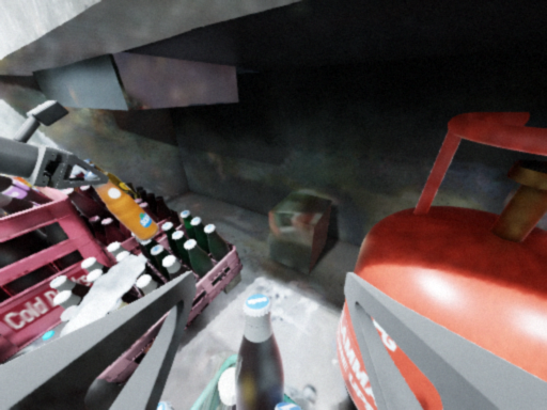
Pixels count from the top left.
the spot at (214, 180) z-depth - 45.4 inches
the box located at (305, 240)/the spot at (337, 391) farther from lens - the box located at (305, 240)
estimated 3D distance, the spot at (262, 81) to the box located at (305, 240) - 24.3 inches
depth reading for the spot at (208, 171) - 44.9 inches
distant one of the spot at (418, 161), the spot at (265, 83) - the spot at (265, 83)
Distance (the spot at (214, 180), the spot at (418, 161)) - 38.5 inches
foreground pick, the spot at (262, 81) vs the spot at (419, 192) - the spot at (419, 192)
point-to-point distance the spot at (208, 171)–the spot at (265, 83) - 23.6 inches
